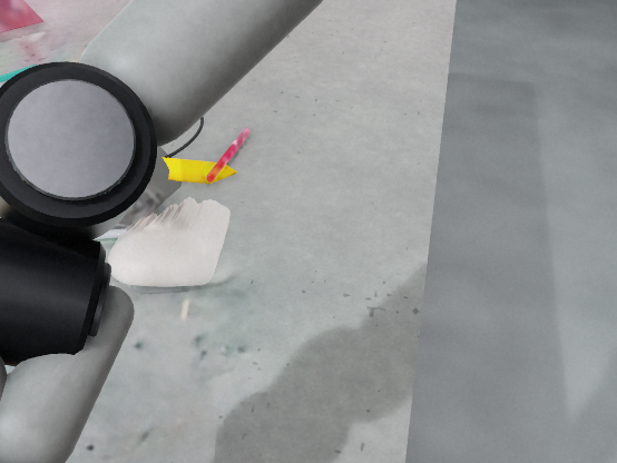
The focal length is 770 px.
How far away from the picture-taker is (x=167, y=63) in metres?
0.31

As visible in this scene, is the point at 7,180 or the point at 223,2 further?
the point at 223,2

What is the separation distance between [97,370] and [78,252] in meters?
0.05

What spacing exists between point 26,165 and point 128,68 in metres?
0.06

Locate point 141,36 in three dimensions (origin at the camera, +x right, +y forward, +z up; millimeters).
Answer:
(-66, 306, 78)

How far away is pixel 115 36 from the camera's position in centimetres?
30.8

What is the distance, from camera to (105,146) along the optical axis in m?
0.29

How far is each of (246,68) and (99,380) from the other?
145mm

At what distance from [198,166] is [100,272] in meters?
0.49

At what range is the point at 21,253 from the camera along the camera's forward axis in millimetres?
302

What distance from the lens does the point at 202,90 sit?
1.048ft

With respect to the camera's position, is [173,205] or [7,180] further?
[173,205]

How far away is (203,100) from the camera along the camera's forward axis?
323 millimetres

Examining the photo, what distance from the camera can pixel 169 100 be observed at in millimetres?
310

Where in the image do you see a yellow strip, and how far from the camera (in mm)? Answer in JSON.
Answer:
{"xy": [179, 170], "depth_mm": 792}

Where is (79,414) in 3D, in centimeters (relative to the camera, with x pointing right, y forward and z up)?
(-8.9, 30.4, -7.1)

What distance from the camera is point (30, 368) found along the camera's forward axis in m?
0.30

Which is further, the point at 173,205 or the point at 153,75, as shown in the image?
the point at 173,205
